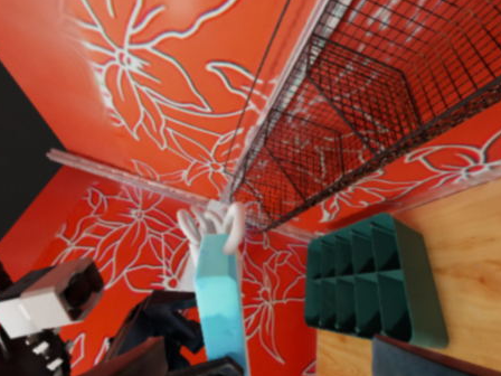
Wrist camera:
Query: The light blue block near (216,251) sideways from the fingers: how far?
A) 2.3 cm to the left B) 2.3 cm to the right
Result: A
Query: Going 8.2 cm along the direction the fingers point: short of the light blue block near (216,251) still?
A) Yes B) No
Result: B
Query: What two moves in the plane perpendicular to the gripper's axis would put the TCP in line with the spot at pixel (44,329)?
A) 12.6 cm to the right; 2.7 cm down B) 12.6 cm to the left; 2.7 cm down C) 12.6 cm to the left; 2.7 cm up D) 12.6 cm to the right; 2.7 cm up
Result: B
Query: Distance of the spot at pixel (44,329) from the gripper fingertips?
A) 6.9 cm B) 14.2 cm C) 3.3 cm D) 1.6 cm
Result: B
